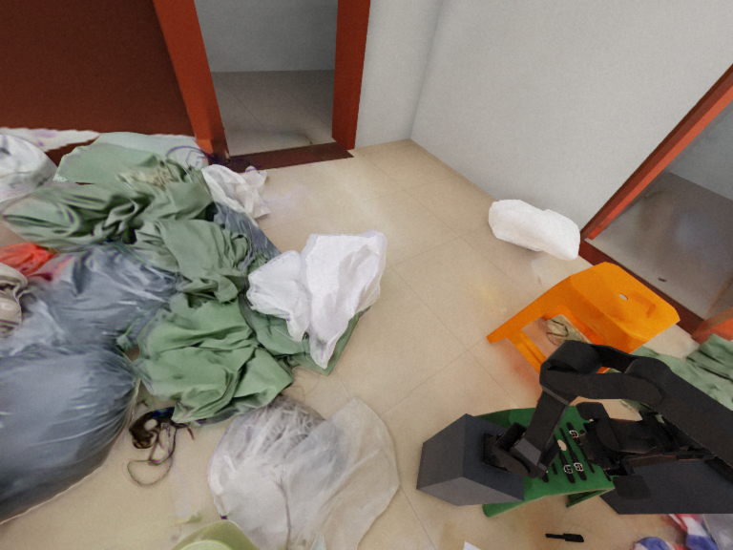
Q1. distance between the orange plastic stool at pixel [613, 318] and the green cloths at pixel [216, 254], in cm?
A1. 148.9

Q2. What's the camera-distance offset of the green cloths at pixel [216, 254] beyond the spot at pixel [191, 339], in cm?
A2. 18.9

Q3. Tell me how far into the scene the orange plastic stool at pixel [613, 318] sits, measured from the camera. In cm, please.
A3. 89.2

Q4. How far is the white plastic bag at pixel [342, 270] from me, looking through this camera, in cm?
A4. 104.1

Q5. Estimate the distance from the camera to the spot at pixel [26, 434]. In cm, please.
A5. 72.3

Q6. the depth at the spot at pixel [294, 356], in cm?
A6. 110.2

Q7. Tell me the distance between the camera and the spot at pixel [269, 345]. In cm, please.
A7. 107.5

